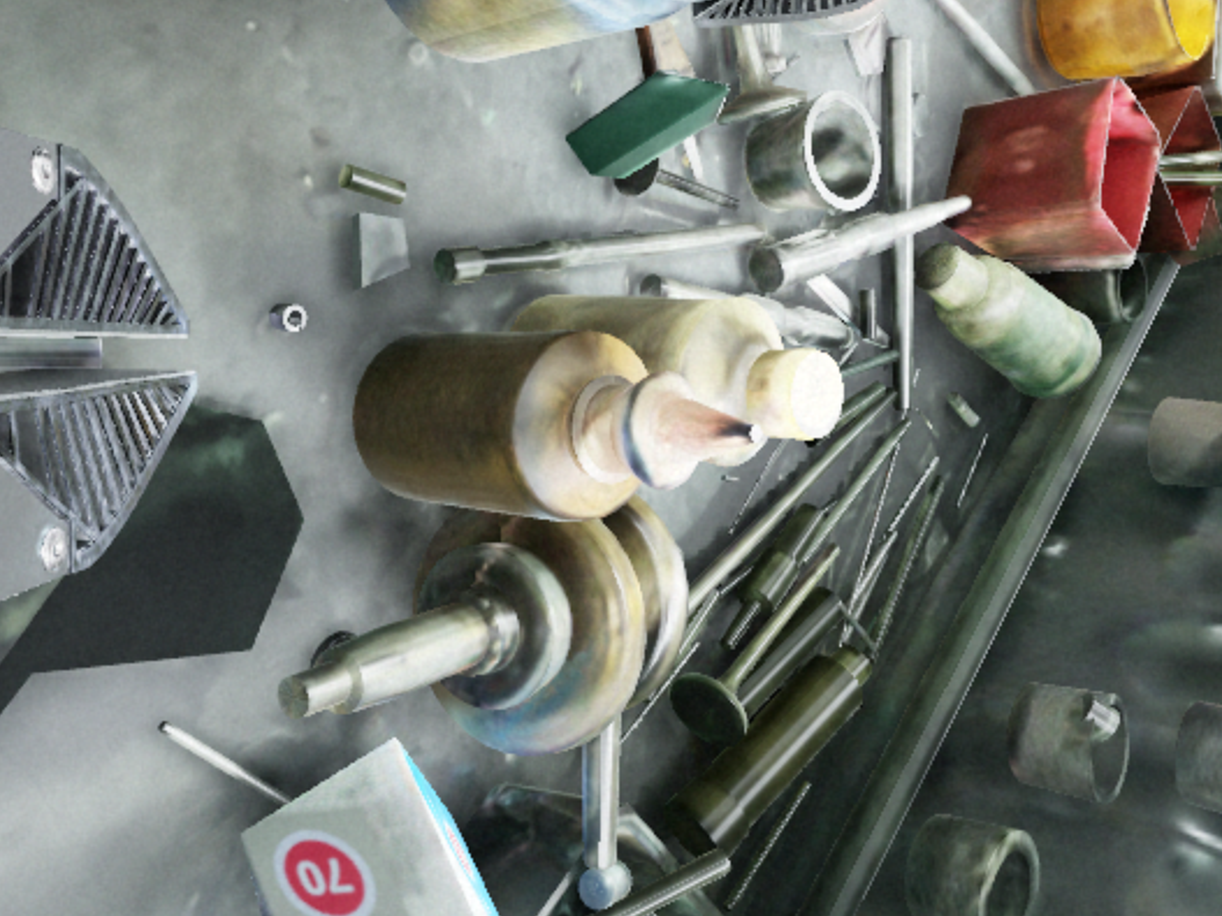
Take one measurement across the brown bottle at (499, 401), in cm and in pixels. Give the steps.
Real size ≈ 5.4 cm
Edge pixels: (493, 512), (504, 331)
Size in pixels = sqrt((504 - 493)^2 + (512 - 331)^2) = 181 px
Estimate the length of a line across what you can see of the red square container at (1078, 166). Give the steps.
Real size ≈ 11.3 cm
Edge pixels: (950, 172), (1157, 163)
Size in pixels = sqrt((1157 - 950)^2 + (172 - 163)^2) = 207 px
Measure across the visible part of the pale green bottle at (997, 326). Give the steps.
Real size ≈ 4.8 cm
Edge pixels: (975, 352), (1034, 283)
Size in pixels = sqrt((1034 - 975)^2 + (352 - 283)^2) = 91 px
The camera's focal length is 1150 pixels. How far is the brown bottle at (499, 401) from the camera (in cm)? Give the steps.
Depth = focal length * real size / size in pixels = 1150 * 5.4 / 181 = 34.3 cm
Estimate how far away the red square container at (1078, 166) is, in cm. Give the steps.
Depth = focal length * real size / size in pixels = 1150 * 11.3 / 207 = 62.8 cm
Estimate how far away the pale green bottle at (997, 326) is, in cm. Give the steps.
Depth = focal length * real size / size in pixels = 1150 * 4.8 / 91 = 60.7 cm
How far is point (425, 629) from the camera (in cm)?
32.8
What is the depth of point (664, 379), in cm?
30.8
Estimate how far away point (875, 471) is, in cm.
58.8
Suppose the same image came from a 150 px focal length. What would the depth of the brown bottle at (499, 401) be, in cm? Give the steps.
Depth = focal length * real size / size in pixels = 150 * 5.4 / 181 = 4.5 cm
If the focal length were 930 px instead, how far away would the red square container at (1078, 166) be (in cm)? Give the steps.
Depth = focal length * real size / size in pixels = 930 * 11.3 / 207 = 50.8 cm
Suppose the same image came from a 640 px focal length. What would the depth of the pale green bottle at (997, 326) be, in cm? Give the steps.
Depth = focal length * real size / size in pixels = 640 * 4.8 / 91 = 33.8 cm
